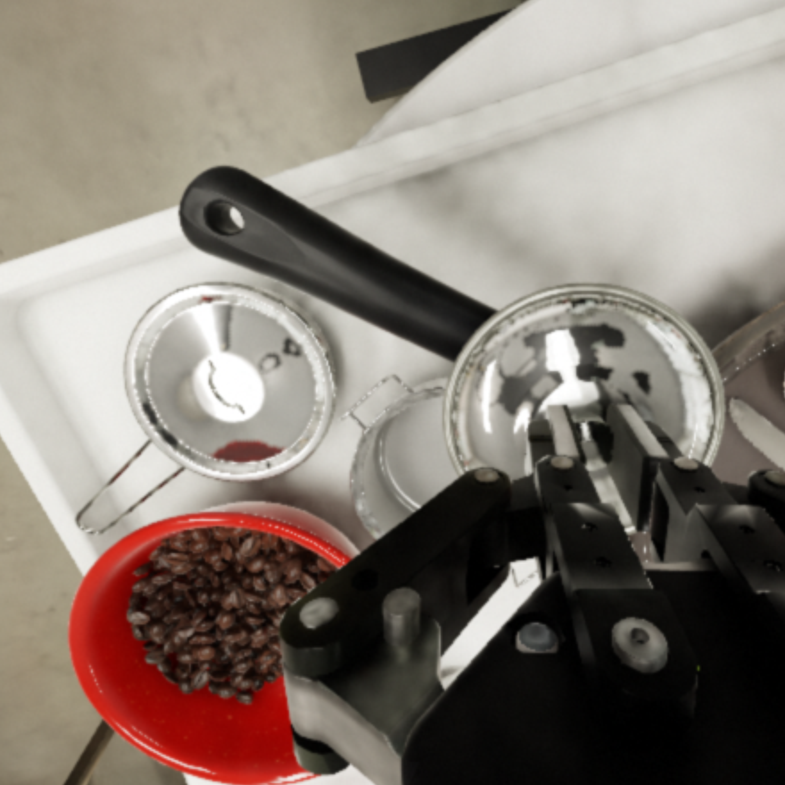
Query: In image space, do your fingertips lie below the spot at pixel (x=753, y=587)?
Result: No.
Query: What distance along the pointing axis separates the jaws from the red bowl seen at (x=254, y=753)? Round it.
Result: Still 0.05 metres.
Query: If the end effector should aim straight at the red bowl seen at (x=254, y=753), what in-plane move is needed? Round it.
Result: It needs 0.15 metres to the left and 0.21 metres down.
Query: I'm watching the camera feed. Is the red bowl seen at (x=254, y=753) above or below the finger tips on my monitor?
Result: The red bowl seen at (x=254, y=753) appears below the finger tips in the image.
